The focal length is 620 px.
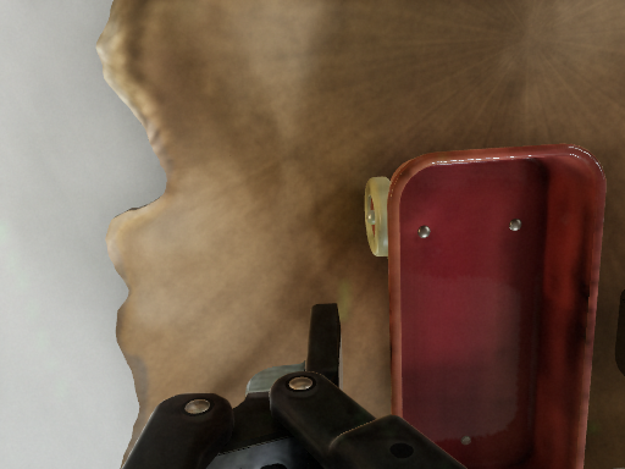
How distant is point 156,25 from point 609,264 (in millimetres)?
143

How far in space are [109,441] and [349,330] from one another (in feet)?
0.32

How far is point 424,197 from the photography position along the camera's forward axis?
157 mm

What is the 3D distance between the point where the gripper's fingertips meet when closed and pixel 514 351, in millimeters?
18

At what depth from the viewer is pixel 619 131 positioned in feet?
0.58

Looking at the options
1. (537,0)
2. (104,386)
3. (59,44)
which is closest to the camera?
(537,0)

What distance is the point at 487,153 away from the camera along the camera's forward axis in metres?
0.14

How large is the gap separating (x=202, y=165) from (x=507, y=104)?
8.6cm

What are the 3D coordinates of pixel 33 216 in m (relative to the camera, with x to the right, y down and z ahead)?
(-0.087, -0.006, 0.194)

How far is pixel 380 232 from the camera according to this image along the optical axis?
161 mm

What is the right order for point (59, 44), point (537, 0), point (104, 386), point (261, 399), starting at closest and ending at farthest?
point (261, 399)
point (537, 0)
point (59, 44)
point (104, 386)

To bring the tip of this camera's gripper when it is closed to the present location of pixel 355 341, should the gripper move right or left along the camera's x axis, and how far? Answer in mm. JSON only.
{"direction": "left", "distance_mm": 29}

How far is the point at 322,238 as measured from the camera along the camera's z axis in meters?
0.18

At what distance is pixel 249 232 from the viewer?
168 mm

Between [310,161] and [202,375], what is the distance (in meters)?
0.07

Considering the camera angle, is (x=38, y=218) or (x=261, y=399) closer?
(x=261, y=399)

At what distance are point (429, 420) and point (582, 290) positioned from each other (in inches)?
2.23

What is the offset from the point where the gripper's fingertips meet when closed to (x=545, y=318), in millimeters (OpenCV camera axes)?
(20, 0, 1)

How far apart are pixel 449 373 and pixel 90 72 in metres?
0.13

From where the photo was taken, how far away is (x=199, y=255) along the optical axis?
0.530ft

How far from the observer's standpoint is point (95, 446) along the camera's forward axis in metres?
0.22

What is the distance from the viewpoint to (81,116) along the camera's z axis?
0.608ft

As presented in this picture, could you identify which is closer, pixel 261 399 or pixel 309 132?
pixel 261 399

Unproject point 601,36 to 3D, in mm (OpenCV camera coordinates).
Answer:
(76, -52, 164)

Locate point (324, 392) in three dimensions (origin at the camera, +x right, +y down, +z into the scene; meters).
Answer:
(0.002, 0.028, 0.110)

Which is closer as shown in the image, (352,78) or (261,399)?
(261,399)

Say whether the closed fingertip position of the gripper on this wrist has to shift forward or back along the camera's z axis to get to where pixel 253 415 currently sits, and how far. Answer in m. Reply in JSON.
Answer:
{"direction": "back", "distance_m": 0.051}
